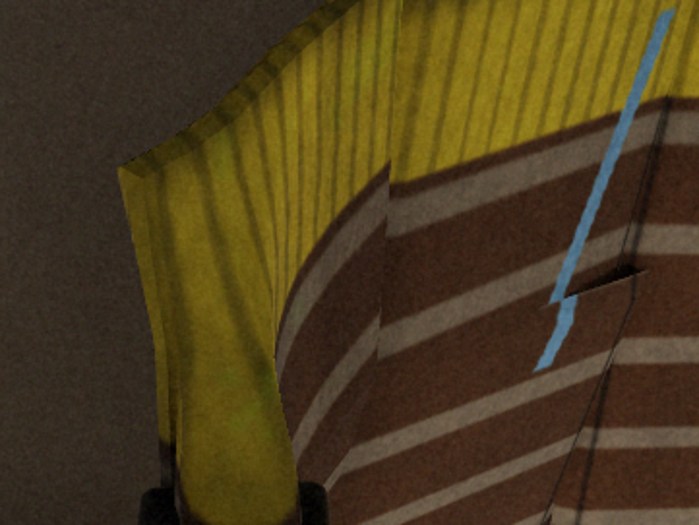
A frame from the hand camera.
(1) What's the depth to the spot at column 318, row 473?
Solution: ~0.237 m
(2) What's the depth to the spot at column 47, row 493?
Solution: ~0.322 m
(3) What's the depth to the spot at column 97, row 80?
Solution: ~0.266 m
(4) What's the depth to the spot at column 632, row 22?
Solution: ~0.251 m
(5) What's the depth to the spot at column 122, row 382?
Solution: ~0.307 m
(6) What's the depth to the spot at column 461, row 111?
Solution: ~0.226 m
